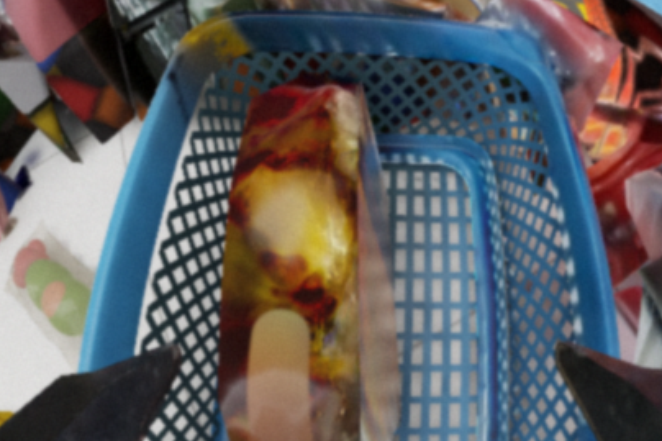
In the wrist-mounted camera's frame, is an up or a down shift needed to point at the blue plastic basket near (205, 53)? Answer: Up
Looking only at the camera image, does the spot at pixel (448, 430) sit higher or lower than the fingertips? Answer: Lower
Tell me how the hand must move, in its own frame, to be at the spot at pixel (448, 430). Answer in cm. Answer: 6.7 centimeters right, 17.4 centimeters down, 16.0 centimeters forward
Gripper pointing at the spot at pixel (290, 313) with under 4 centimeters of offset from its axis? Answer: No
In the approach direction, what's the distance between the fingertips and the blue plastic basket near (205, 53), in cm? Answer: Roughly 21.8 centimeters
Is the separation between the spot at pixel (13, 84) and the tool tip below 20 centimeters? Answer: No
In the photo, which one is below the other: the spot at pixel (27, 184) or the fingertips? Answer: The fingertips
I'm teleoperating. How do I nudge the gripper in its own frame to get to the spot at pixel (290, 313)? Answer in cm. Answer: 4.3 centimeters left, 4.1 centimeters down, 10.8 centimeters forward
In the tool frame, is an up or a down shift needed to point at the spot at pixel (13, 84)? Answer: Up
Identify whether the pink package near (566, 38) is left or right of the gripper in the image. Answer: Right
